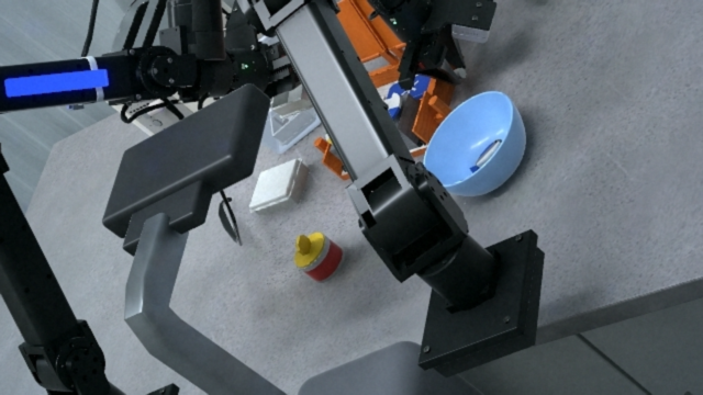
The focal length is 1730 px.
From this vantage point, how far off is the food tin at pixel (320, 269)?
(A) 318 centimeters (B) 206 centimeters
Answer:
(B)
Verify: the point at (68, 206) has smaller depth from the camera than the blue bowl at pixel (469, 131).
(A) Yes (B) No
Answer:
(B)
how far is it the white block at pixel (287, 190) to the food tin at pixel (320, 269)
(A) 19 centimeters (B) 29 centimeters (C) 46 centimeters
Answer:
(A)
What depth does the camera see the white block at pixel (287, 190) at?
(A) 865 centimeters (B) 438 centimeters (C) 221 centimeters (D) 112 centimeters
Answer:
(C)
Going by depth from the camera, is the yellow lid at pixel (314, 245) the nearer one relative to the point at (191, 106)?
(A) No (B) Yes
Answer:
(B)
